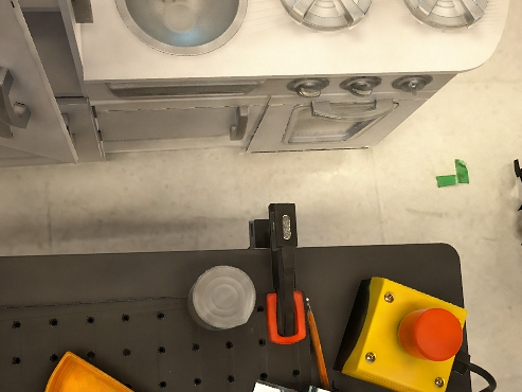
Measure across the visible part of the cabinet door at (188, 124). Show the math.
Physical size ≈ 22.4 cm
Edge pixels: (99, 128), (247, 122)
Size in the image = √((247 - 99)² + (128 - 122)²) = 148 px
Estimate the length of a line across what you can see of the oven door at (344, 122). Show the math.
Physical size ≈ 24.7 cm
Edge pixels: (257, 127), (404, 120)
Size in the image = √((404 - 257)² + (127 - 120)²) = 147 px
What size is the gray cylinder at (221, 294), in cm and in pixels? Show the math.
Physical size ≈ 4.3 cm
Edge pixels: (221, 266), (221, 329)
Size in the image = 329 - 266 = 63 px
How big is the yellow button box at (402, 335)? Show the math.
Physical size ≈ 7.8 cm
Edge pixels: (385, 388), (418, 291)
Size in the image = √((418 - 385)² + (388 - 291)²) = 102 px
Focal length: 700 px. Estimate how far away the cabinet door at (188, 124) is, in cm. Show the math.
Depth = focal length × physical size / size in the image = 700 × 22.4 / 148 = 105.9 cm
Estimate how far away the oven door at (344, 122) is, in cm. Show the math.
Depth = focal length × physical size / size in the image = 700 × 24.7 / 147 = 117.6 cm
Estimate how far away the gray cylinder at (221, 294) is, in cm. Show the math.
Depth = focal length × physical size / size in the image = 700 × 4.3 / 63 = 47.8 cm
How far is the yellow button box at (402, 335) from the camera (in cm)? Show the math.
Depth = focal length × physical size / size in the image = 700 × 7.8 / 102 = 53.5 cm
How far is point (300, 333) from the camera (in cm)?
54.3
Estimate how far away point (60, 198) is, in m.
1.231
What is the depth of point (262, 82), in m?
0.909
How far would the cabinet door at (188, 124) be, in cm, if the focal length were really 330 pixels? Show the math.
Depth = focal length × physical size / size in the image = 330 × 22.4 / 148 = 49.9 cm
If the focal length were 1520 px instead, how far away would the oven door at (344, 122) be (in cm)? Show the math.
Depth = focal length × physical size / size in the image = 1520 × 24.7 / 147 = 255.4 cm
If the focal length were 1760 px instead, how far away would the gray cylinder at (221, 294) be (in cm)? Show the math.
Depth = focal length × physical size / size in the image = 1760 × 4.3 / 63 = 120.1 cm
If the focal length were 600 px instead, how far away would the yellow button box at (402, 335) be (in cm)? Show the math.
Depth = focal length × physical size / size in the image = 600 × 7.8 / 102 = 45.9 cm
